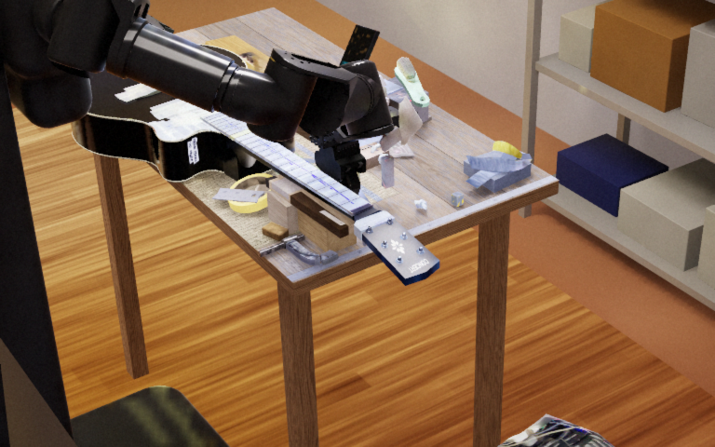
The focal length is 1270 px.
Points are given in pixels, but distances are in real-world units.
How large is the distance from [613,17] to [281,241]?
1581 millimetres

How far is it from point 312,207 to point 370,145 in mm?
336

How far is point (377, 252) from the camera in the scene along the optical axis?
2.08m

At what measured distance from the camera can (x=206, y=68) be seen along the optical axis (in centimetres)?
181.9

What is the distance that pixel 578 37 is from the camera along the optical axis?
3.60 metres

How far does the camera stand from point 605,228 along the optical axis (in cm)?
369.7

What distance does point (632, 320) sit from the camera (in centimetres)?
349.7

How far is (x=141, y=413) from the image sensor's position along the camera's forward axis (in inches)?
110.65

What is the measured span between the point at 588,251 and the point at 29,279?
205.7cm

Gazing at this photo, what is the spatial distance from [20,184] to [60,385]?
1.377 feet

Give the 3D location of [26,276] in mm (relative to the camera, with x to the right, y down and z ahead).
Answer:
(-563, 89, 2158)

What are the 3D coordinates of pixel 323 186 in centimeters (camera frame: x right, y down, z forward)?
(-5.9, -6.4, 220.6)

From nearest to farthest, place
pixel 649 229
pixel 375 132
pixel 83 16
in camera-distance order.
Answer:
pixel 83 16, pixel 375 132, pixel 649 229

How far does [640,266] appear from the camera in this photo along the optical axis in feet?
12.21

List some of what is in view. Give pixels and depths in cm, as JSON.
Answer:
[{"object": "blue-grey block", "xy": [498, 184], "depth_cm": 237.1}, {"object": "yellow masking tape roll", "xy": [257, 207], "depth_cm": 231.7}, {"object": "mint green brush", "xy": [413, 91], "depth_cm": 256.8}]

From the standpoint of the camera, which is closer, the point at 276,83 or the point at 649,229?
the point at 276,83

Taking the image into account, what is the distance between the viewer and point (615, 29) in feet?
11.30

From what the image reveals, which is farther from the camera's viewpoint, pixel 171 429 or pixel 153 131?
pixel 171 429
